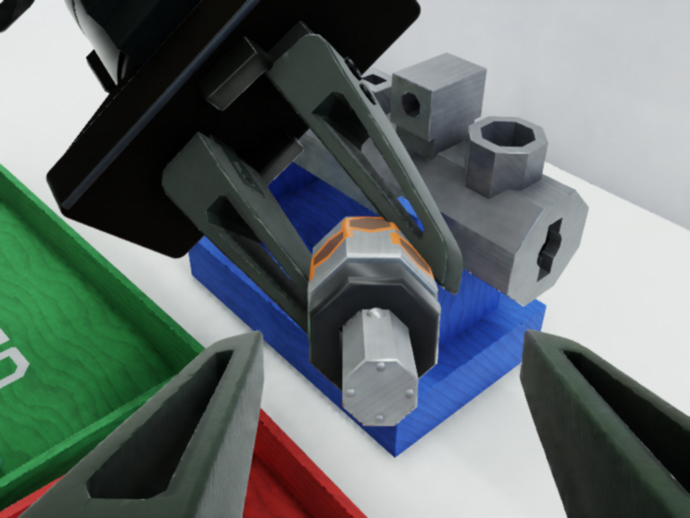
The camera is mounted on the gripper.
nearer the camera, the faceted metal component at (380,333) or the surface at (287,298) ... the faceted metal component at (380,333)
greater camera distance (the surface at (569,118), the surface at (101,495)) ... the surface at (569,118)
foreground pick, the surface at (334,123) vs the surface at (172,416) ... the surface at (172,416)
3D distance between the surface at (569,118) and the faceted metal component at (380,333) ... 0.395 m
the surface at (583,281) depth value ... 0.400 m
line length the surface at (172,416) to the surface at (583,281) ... 0.342 m
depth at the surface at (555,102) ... 0.482 m
